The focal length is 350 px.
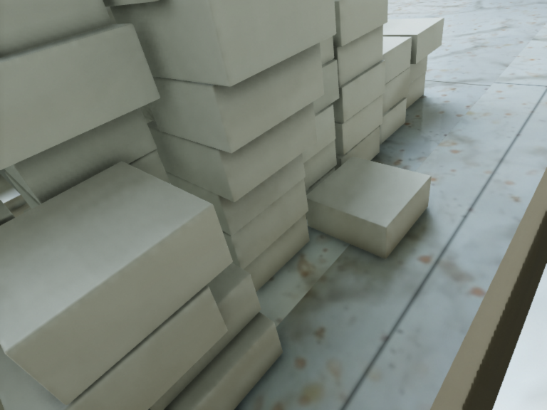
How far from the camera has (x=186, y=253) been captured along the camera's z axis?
0.174 metres

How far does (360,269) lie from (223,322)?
0.182m

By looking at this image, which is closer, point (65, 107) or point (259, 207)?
point (65, 107)

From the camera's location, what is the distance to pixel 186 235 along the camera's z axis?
0.558 feet

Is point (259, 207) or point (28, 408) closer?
point (28, 408)

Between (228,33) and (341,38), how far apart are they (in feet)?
0.764

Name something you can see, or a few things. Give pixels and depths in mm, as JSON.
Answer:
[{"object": "rectangular block", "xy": [114, 61], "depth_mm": 192}]

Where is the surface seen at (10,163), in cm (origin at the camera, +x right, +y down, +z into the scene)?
(-12.9, -2.0, 17.1)

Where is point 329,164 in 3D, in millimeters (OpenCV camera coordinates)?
(68, -50, 424)

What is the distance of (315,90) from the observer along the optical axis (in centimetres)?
25.9

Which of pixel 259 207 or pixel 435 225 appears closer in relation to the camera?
pixel 259 207

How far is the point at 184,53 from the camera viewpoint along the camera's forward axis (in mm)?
193

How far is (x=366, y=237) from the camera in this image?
35.4 centimetres

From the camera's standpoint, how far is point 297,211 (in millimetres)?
351

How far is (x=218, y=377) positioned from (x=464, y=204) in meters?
0.324

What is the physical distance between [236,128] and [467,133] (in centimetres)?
44.0

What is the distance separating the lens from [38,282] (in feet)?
0.498

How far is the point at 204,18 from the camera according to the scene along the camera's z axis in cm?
16.7
